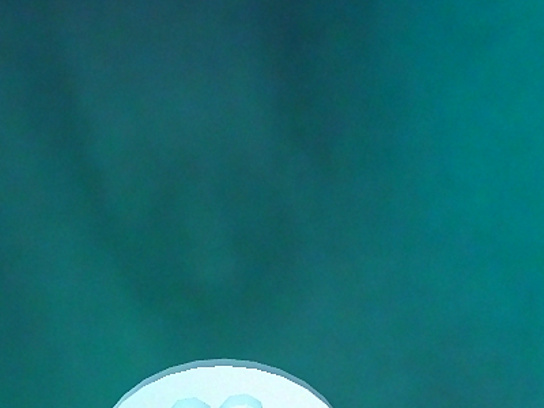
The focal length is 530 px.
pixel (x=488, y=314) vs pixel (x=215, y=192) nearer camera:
pixel (x=215, y=192)
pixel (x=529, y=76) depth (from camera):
159 mm
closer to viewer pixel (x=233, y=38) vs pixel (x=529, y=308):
pixel (x=233, y=38)
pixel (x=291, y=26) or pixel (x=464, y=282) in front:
pixel (x=291, y=26)
